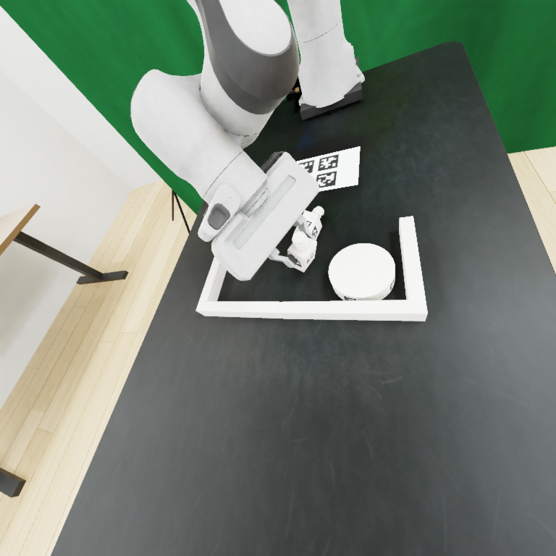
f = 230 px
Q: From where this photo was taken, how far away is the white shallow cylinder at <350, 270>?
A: approx. 37.3 centimetres
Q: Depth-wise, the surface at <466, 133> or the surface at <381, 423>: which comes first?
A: the surface at <381, 423>
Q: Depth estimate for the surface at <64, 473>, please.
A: approx. 128.7 centimetres
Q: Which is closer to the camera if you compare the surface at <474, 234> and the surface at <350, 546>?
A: the surface at <350, 546>
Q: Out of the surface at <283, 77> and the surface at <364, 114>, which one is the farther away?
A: the surface at <364, 114>
